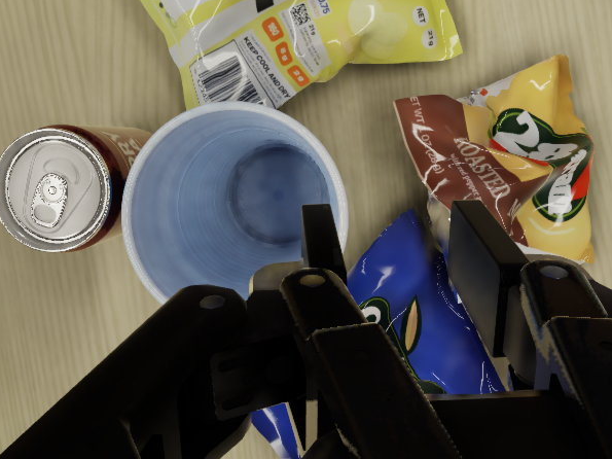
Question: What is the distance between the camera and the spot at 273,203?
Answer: roughly 38.5 cm

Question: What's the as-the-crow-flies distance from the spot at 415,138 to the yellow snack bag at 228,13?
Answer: roughly 10.8 cm

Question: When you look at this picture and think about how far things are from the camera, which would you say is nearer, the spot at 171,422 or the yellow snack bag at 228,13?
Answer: the spot at 171,422

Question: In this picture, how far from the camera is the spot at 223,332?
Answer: roughly 11.3 cm

